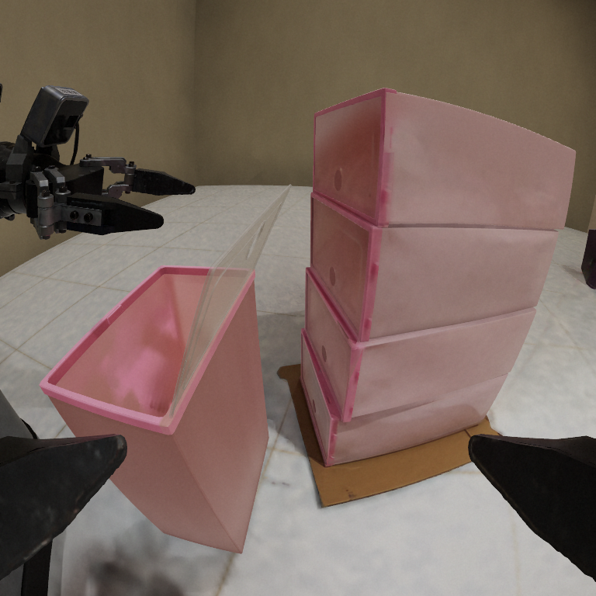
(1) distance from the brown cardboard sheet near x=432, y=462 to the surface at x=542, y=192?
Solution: 40.9 centimetres.
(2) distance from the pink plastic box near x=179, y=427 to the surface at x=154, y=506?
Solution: 16.9 centimetres.
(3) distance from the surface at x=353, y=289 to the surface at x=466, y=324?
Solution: 14.5 centimetres.
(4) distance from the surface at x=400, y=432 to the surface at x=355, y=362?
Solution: 18.6 centimetres.
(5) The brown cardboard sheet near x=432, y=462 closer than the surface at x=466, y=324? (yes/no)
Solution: No.
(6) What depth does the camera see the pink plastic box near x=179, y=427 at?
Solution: 15.8 centimetres.
